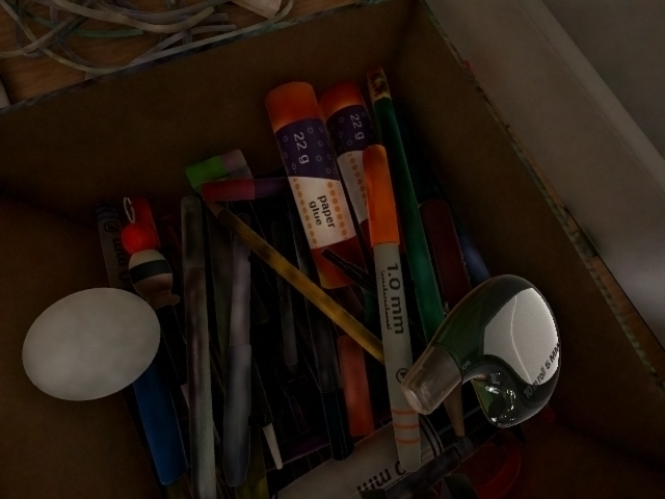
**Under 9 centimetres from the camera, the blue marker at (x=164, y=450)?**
no

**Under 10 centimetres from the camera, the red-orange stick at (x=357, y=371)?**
no

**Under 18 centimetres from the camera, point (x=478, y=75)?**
no

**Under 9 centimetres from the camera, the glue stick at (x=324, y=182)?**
no

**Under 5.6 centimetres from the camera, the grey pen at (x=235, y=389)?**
no

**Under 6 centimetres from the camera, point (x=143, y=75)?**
no

